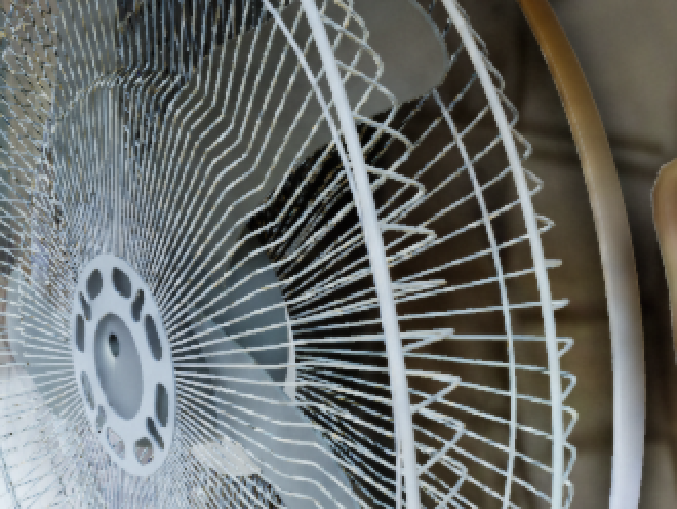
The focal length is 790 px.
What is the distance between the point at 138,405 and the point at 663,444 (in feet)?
0.669

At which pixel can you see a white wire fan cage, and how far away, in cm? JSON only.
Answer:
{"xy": [132, 434], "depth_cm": 31.3}

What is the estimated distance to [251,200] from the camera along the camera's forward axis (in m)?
0.283

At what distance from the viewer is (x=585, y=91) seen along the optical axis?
0.217m

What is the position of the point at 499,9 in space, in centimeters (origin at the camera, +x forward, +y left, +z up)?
(24.4, -4.9, 8.0)

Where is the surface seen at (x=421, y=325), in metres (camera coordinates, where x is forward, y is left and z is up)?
(0.277, -0.029, -0.025)

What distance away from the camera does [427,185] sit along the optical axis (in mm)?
271

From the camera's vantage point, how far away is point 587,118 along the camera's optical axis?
0.212 metres

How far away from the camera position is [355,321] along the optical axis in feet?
0.991

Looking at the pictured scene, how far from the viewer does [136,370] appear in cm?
31.0

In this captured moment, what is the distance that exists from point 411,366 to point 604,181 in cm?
10.7

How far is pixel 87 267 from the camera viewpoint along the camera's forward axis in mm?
328

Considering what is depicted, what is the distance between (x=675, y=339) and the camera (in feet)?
0.565
